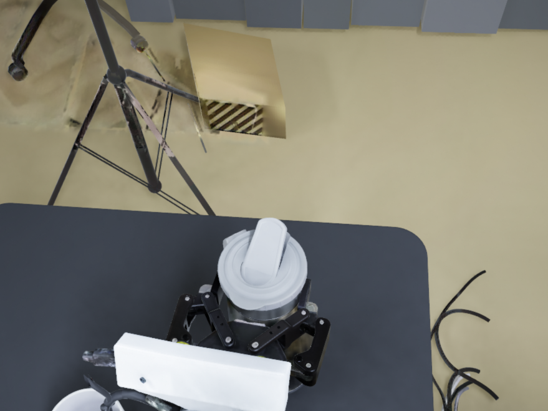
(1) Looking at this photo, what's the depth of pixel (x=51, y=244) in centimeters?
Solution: 93.5 centimeters
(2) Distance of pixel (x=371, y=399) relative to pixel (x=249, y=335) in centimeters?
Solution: 29.0 centimeters
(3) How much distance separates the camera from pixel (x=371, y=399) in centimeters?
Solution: 79.0 centimeters
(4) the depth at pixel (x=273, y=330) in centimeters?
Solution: 57.0 centimeters
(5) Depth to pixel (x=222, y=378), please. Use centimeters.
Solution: 45.6 centimeters
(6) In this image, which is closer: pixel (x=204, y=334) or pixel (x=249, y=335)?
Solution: pixel (x=249, y=335)
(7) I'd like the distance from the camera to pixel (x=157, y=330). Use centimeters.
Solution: 85.2 centimeters
